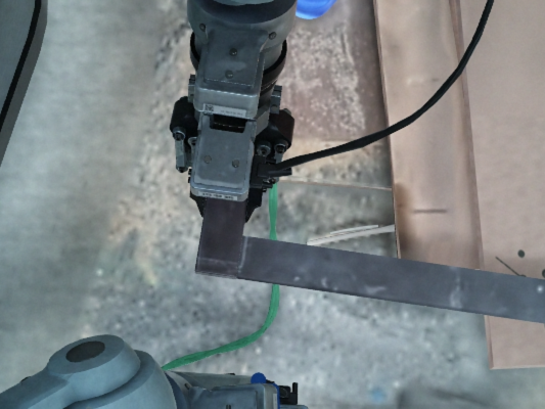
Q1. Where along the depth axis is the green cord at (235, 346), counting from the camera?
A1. 4.0 ft.

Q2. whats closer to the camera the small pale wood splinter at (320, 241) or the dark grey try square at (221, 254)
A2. The dark grey try square.

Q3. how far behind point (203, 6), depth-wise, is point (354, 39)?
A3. 1.2 ft.

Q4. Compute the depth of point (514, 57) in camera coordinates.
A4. 3.9 ft.

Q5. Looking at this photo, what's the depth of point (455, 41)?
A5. 4.1 ft.

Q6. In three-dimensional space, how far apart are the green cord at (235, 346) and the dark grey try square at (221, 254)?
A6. 0.5 ft.

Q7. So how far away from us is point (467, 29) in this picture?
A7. 3.9 ft.

